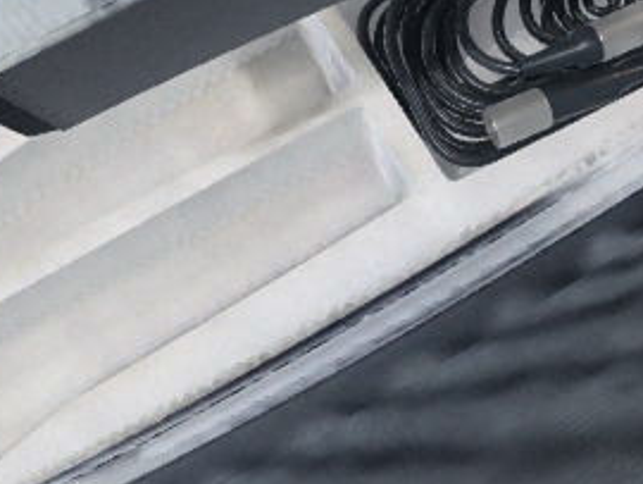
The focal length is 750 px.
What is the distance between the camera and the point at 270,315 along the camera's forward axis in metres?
0.288

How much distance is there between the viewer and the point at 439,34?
1.071 feet

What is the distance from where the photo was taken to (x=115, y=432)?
29.0 cm

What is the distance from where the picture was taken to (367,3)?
326 mm

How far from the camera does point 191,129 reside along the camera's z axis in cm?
34.3

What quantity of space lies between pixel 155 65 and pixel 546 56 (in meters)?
0.189

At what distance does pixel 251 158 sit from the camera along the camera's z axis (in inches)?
11.56

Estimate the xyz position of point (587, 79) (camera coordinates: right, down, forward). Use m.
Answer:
(0.110, -0.066, 0.292)

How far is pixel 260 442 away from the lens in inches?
10.84

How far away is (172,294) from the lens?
0.338 m

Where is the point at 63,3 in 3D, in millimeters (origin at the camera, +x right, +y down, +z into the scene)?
(-47, -41, 123)

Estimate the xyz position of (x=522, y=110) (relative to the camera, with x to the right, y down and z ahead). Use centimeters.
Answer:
(8.1, -5.3, 29.1)

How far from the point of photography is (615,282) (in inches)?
9.49
